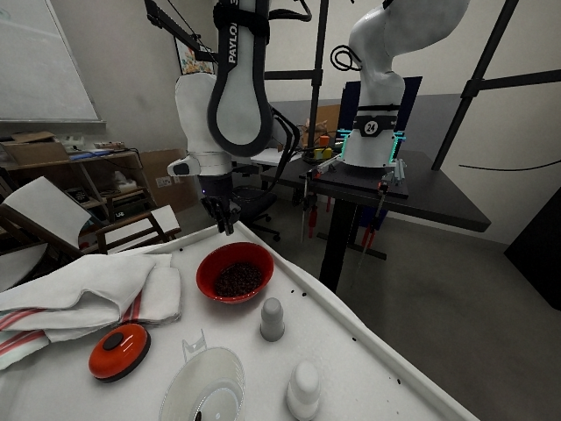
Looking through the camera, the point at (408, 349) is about eight hundred eighty-seven millimetres away.
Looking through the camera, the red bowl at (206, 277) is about three hundred sixty millimetres away.
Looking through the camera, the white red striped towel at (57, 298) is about two hundred ninety-one millimetres away.
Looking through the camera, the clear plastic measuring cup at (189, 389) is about two hundred five millimetres away.
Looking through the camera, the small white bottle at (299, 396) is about one hundred ninety-one millimetres away.
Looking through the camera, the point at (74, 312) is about two hundred seventy-eight millimetres away.
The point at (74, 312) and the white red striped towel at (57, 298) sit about fifty-one millimetres from each other.
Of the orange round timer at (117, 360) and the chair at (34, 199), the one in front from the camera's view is the orange round timer.
